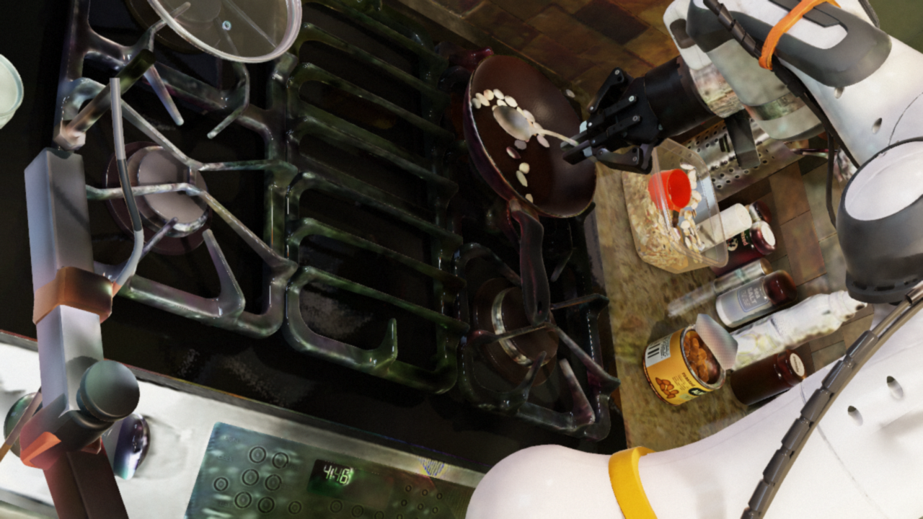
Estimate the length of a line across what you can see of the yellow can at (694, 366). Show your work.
Actual span ≈ 8.2 cm
Opposite edges: (674, 332), (709, 391)
Apparent span = √((709 - 674)² + (391 - 332)²) = 69 px
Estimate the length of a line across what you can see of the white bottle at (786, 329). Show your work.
Actual span ≈ 5.1 cm
Opposite edges: (779, 311), (795, 348)
Apparent span = √((795 - 779)² + (348 - 311)²) = 40 px
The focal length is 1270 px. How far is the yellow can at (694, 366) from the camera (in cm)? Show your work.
Depth = focal length · actual span / apparent span = 1270 · 8.2 / 69 = 150.9 cm
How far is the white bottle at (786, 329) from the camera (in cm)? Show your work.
Depth = focal length · actual span / apparent span = 1270 · 5.1 / 40 = 161.9 cm
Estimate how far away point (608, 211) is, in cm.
164.3
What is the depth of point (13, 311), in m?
0.969
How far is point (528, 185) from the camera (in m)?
1.422
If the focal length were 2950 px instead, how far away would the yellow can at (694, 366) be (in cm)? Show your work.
Depth = focal length · actual span / apparent span = 2950 · 8.2 / 69 = 350.6 cm
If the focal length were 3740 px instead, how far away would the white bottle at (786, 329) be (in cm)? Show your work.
Depth = focal length · actual span / apparent span = 3740 · 5.1 / 40 = 476.9 cm
